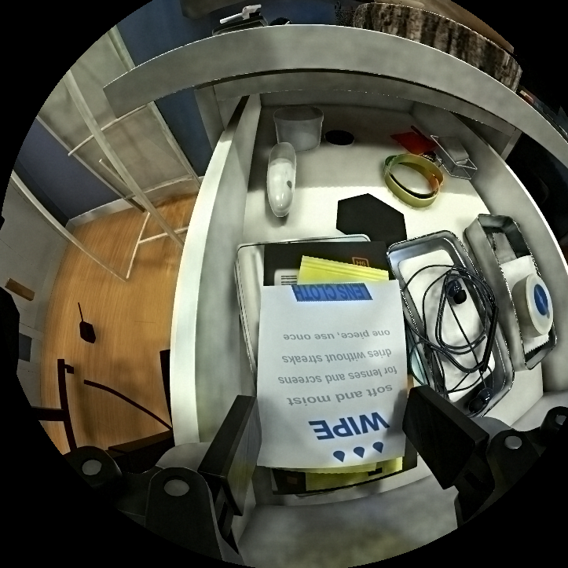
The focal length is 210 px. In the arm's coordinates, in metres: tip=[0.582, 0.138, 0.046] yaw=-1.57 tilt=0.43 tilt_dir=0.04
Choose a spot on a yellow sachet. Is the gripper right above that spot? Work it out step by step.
Yellow sachet: at (332, 480)
Spot straight below the gripper: (327, 400)
Offset right in the picture ≈ 0.004 m
Offset up in the picture ≈ -0.052 m
Picture right, in the arm's axes = (cos(yaw), sin(yaw)) = (cos(-1.57), sin(-1.57)) = (0.001, -1.000)
Picture up, in the arm's axes = (-sin(yaw), cos(yaw)) = (1.000, 0.001)
Move = offset right × picture right + offset up × picture up = 0.004 × (0.001, -1.000) + (-0.052) × (1.000, 0.001) = (-0.052, -0.004) m
New position = tip + move = (0.582, 0.138) + (-0.052, -0.004) = (0.530, 0.134) m
Length of the move = √((-0.052)² + (-0.004)²) = 0.052 m
Lined up (within 0.02 m)? 0.052 ≥ 0.02, so no
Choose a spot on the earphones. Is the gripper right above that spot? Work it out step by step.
Earphones: at (456, 290)
Spot straight below the gripper: (327, 400)
Offset right in the picture ≈ 0.103 m
Offset up in the picture ≈ 0.062 m
Picture right, in the arm's axes = (cos(yaw), sin(yaw)) = (cos(-1.57), sin(-1.57)) = (0.001, -1.000)
Picture up, in the arm's axes = (-sin(yaw), cos(yaw)) = (1.000, 0.001)
Move = offset right × picture right + offset up × picture up = 0.103 × (0.001, -1.000) + 0.062 × (1.000, 0.001) = (0.062, -0.103) m
New position = tip + move = (0.582, 0.138) + (0.062, -0.103) = (0.644, 0.035) m
Length of the move = √(0.062² + (-0.103)²) = 0.120 m
Lined up (within 0.02 m)? 0.120 ≥ 0.02, so no
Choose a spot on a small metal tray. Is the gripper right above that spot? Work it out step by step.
Small metal tray: at (489, 258)
Spot straight below the gripper: (327, 400)
Offset right in the picture ≈ 0.152 m
Offset up in the picture ≈ 0.087 m
Picture right, in the arm's axes = (cos(yaw), sin(yaw)) = (cos(-1.57), sin(-1.57)) = (0.001, -1.000)
Picture up, in the arm's axes = (-sin(yaw), cos(yaw)) = (1.000, 0.001)
Move = offset right × picture right + offset up × picture up = 0.152 × (0.001, -1.000) + 0.087 × (1.000, 0.001) = (0.087, -0.152) m
New position = tip + move = (0.582, 0.138) + (0.087, -0.152) = (0.669, -0.014) m
Length of the move = √(0.087² + (-0.152)²) = 0.175 m
Lined up (within 0.02 m)? 0.175 ≥ 0.02, so no
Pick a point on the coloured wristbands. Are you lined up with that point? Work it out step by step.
Coloured wristbands: at (434, 180)
Spot straight below the gripper: (327, 400)
Offset right in the picture ≈ 0.132 m
Offset up in the picture ≈ 0.190 m
Picture right, in the arm's axes = (cos(yaw), sin(yaw)) = (cos(-1.57), sin(-1.57)) = (0.001, -1.000)
Picture up, in the arm's axes = (-sin(yaw), cos(yaw)) = (1.000, 0.001)
Move = offset right × picture right + offset up × picture up = 0.132 × (0.001, -1.000) + 0.190 × (1.000, 0.001) = (0.190, -0.132) m
New position = tip + move = (0.582, 0.138) + (0.190, -0.132) = (0.772, 0.006) m
Length of the move = √(0.190² + (-0.132)²) = 0.231 m
Lined up (within 0.02 m)? 0.231 ≥ 0.02, so no
